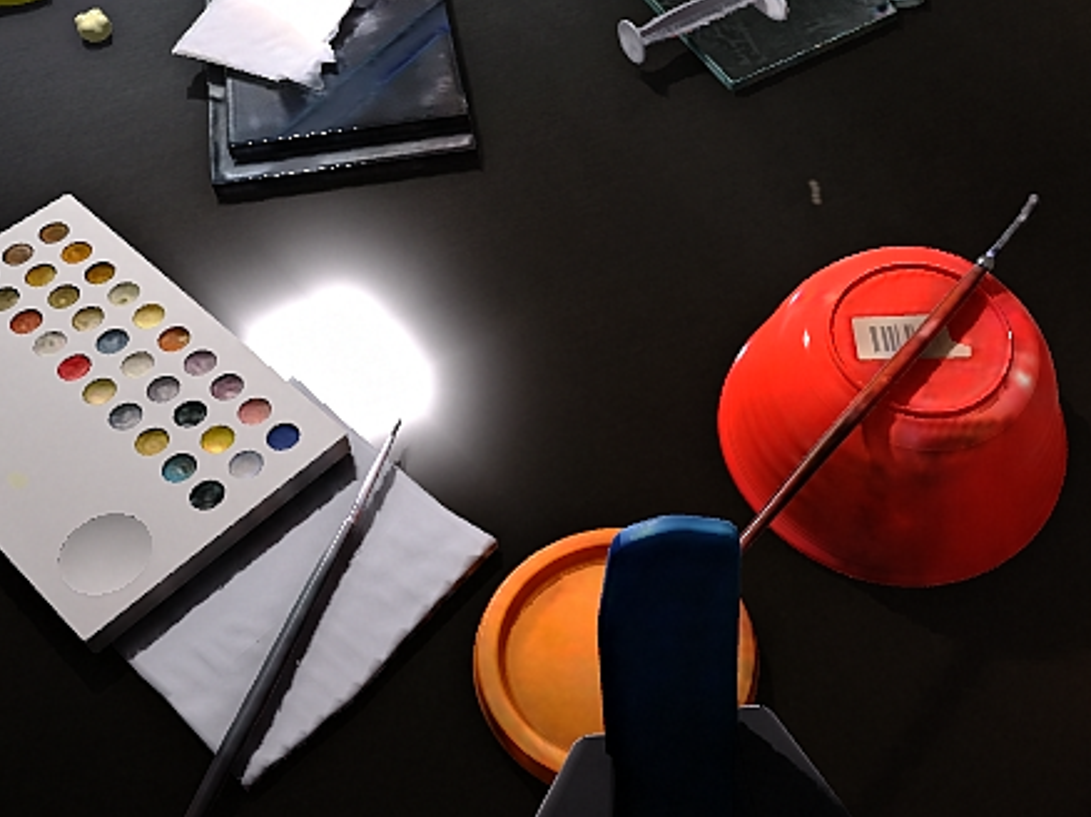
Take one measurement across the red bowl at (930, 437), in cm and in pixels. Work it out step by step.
Actual size ≈ 8.8 cm
Edges: (859, 579), (1050, 358)
Size in pixels = √((1050 − 859)² + (579 − 358)²) = 292 px
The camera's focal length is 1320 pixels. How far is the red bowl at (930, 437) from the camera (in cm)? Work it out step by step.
Distance from the camera = focal length × actual size / size in pixels = 1320 × 8.8 / 292 = 39.8 cm
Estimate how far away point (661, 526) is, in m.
0.09
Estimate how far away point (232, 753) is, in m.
0.35
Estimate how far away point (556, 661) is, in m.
0.38
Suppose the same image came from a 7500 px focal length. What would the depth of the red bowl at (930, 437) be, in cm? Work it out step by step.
Distance from the camera = focal length × actual size / size in pixels = 7500 × 8.8 / 292 = 226.0 cm
